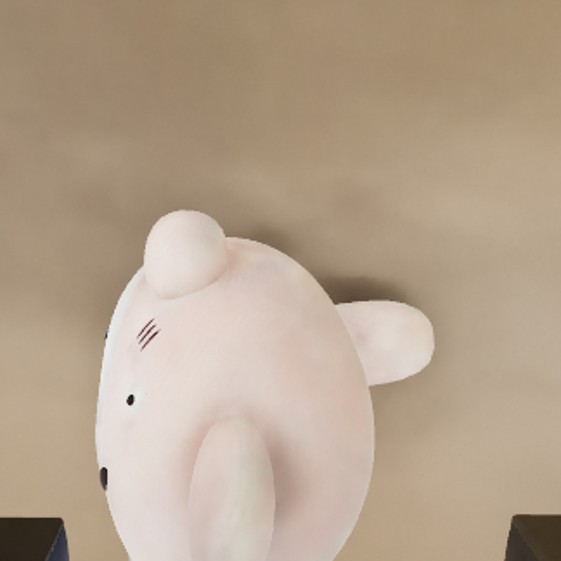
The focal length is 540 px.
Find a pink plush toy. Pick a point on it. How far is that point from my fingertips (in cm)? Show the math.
Where the fingertips would meet: pixel (280, 540), depth: about 7.3 cm
Pink plush toy: pixel (260, 369), depth: about 10.5 cm
Forward = object depth - fingertip depth = 10.5 - 7.3 = 3.2 cm
Right of the fingertips: about -0.1 cm
Down from the fingertips: about -1.6 cm
Total distance = sqrt(forward^2 + right^2 + down^2) = sqrt(3.2^2 + (-0.1)^2 + (-1.6)^2) = 3.6 cm
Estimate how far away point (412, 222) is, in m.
0.18
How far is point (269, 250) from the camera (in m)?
0.14
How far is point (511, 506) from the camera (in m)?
0.20
